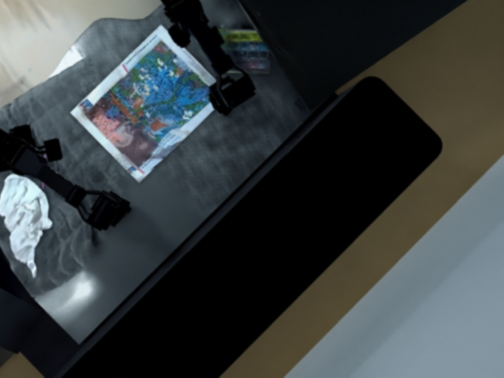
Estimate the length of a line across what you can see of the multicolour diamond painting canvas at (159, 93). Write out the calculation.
Physical size ≈ 38.6 cm
Edges: (104, 147), (195, 59)
Size in the image = √((195 - 104)² + (147 - 59)²) = 127 px
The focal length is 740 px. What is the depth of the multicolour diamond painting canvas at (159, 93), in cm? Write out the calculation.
Distance from the camera = focal length × physical size / size in the image = 740 × 38.6 / 127 = 224.9 cm
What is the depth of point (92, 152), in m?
2.238
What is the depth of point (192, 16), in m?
1.860
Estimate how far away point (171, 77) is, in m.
2.247
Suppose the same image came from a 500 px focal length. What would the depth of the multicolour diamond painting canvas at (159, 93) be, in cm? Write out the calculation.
Distance from the camera = focal length × physical size / size in the image = 500 × 38.6 / 127 = 152.0 cm
